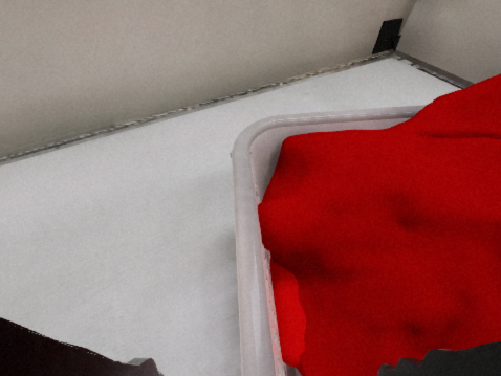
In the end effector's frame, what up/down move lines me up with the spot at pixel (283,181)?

up by 4.2 cm

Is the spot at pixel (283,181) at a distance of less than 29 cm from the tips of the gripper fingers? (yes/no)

yes

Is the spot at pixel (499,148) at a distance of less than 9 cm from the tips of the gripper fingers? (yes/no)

no

